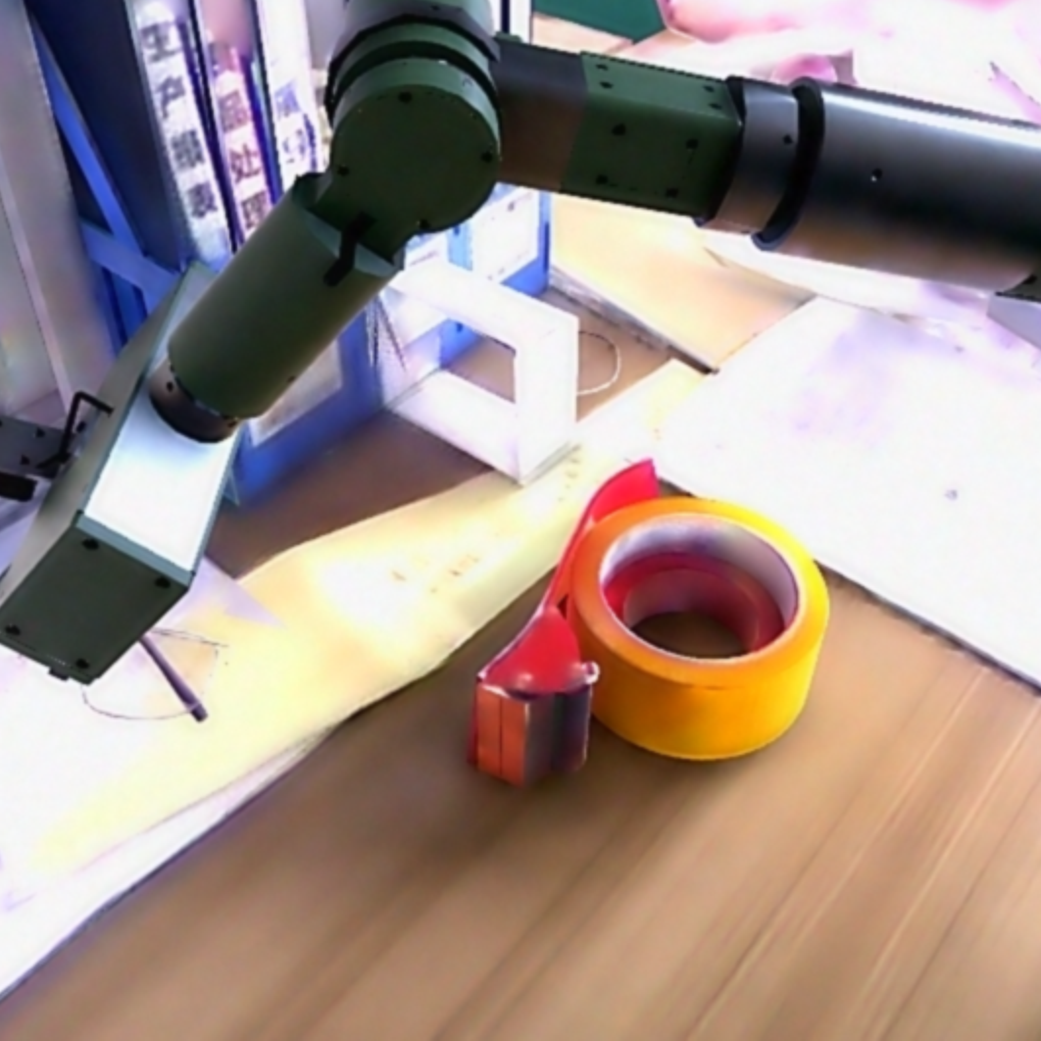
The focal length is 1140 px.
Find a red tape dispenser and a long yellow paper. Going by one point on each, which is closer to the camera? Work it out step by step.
Red tape dispenser: pixel (638, 698), depth ≈ 47.7 cm
Long yellow paper: pixel (426, 555), depth ≈ 58.9 cm
Depths: 47.7 < 58.9
Answer: red tape dispenser
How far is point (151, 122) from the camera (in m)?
0.498
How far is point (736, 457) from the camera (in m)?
0.642
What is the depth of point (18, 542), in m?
0.599
